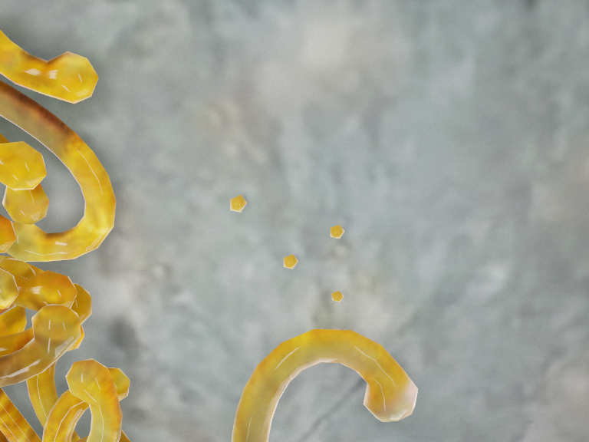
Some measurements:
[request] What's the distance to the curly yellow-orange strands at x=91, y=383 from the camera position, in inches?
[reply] 4.6 in
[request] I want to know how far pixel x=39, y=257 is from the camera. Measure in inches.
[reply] 4.8 in
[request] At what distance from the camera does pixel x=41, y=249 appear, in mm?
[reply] 122 mm
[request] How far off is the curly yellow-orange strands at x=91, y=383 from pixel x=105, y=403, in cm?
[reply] 0.5 cm
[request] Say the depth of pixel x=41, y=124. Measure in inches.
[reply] 4.5 in
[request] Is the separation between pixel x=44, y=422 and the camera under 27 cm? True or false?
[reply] true
